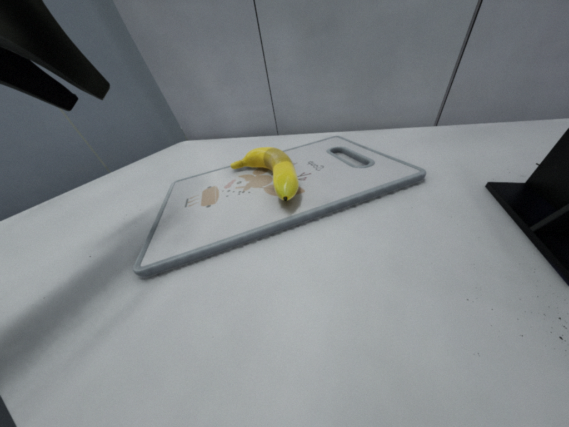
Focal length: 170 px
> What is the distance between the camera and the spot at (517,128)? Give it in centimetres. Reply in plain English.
Roughly 30.3 cm.
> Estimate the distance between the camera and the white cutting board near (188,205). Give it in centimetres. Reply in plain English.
Depth: 25.9 cm.
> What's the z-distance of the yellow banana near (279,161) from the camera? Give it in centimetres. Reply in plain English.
It's roughly 24.4 cm from the lens.
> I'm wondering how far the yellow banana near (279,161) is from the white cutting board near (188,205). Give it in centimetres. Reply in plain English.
Close to 15.0 cm.
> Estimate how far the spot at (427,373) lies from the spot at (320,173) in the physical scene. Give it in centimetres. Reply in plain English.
Just about 23.0 cm.
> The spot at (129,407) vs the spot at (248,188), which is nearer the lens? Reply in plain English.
That would be the spot at (129,407).
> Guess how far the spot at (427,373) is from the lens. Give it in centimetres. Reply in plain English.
The spot at (427,373) sits about 9.6 cm away.
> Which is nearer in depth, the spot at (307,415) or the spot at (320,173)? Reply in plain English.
The spot at (307,415) is in front.
